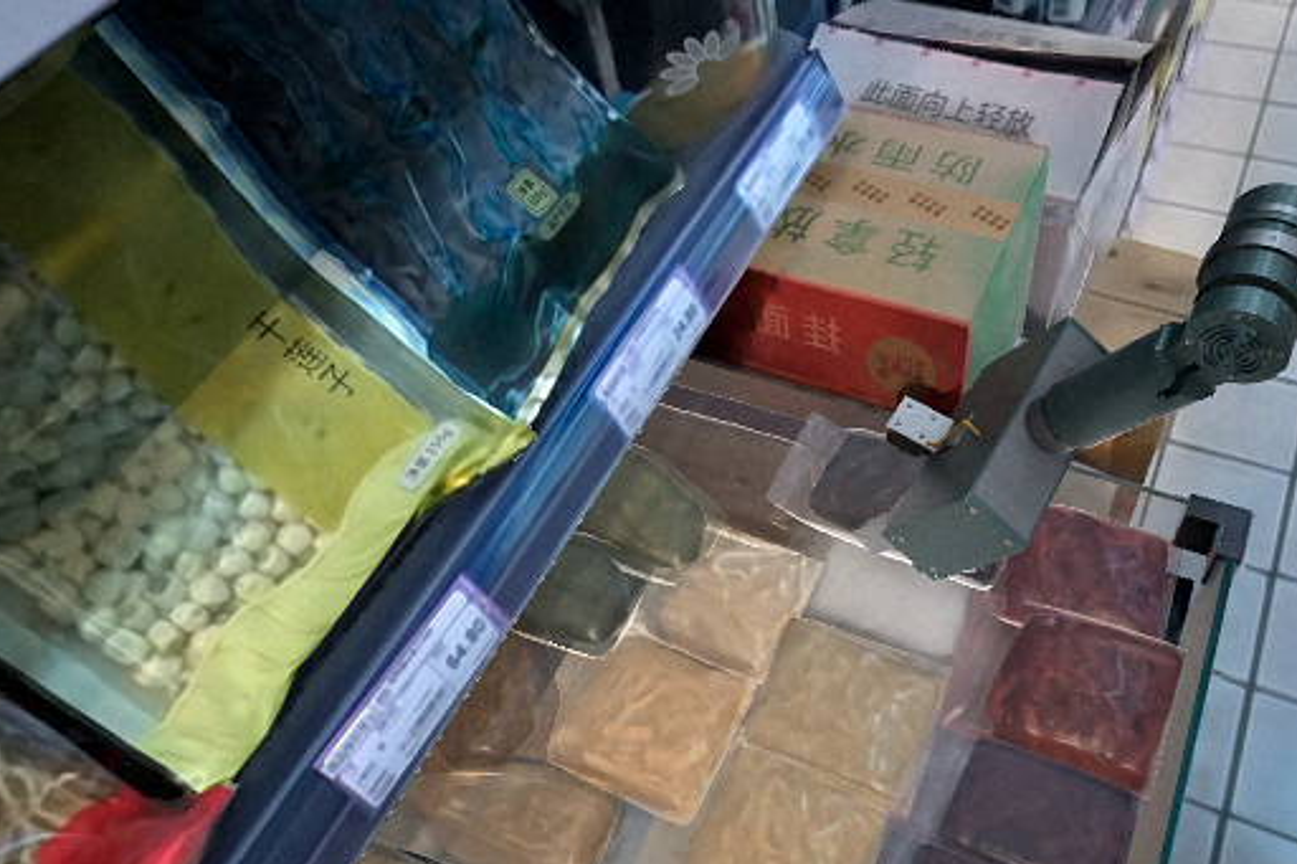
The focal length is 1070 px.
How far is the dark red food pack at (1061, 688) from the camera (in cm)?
69.8
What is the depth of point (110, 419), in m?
0.389
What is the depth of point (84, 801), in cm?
37.9
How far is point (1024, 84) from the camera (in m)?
1.081
